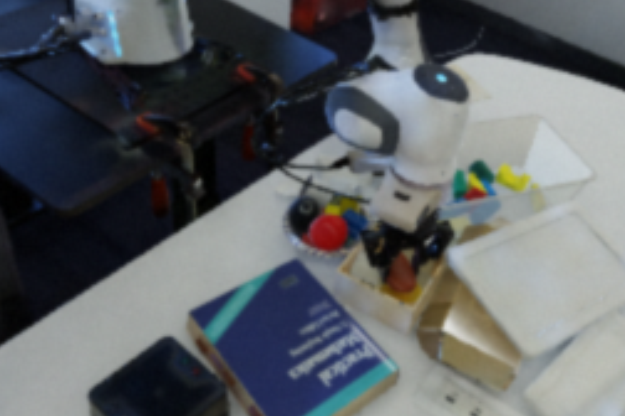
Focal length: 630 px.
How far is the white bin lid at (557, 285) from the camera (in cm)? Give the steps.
Physical span: about 20.8 cm
Edges: (518, 221), (584, 329)
Apparent span = sqrt((584 - 518)^2 + (329 - 221)^2) = 127 px
Depth = focal length * physical span / apparent span = 630 * 20.8 / 127 = 103.2 cm
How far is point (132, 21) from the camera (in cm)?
98.7
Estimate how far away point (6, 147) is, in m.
0.91
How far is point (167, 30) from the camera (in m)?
1.02
